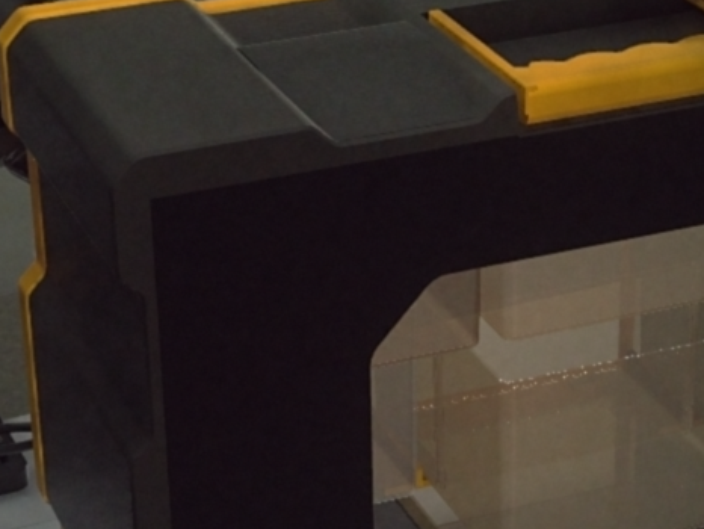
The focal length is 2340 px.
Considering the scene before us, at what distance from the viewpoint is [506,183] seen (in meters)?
0.783

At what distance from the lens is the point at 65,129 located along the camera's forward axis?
2.543 feet

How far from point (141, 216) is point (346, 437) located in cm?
11.7

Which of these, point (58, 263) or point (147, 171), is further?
point (58, 263)

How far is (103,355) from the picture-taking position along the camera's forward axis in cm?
81.9

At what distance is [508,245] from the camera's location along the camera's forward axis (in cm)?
79.3

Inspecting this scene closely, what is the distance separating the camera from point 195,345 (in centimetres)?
76.4

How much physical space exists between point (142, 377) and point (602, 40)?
217 mm

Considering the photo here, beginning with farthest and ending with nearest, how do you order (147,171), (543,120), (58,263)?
(58,263)
(543,120)
(147,171)

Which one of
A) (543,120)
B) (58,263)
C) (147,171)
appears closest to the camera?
(147,171)

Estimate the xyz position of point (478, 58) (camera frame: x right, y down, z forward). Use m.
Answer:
(0.043, -0.071, 0.804)

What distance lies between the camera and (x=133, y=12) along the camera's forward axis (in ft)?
2.780

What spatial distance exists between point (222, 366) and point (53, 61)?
126 millimetres

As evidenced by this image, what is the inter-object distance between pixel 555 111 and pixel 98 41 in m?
0.164

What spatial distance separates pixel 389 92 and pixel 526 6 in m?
0.095

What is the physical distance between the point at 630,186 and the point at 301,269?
4.75 inches

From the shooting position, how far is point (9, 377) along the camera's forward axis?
2.593 meters

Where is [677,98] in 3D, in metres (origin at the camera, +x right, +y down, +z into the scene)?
(0.111, -0.057, 0.802)

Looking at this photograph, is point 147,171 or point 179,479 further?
point 179,479

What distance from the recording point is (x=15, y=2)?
3.182 ft

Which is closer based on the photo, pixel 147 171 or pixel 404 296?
pixel 147 171

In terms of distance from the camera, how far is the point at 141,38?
0.823 metres

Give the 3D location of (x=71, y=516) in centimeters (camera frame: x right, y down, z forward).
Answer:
(-10.6, 9.5, 88.3)
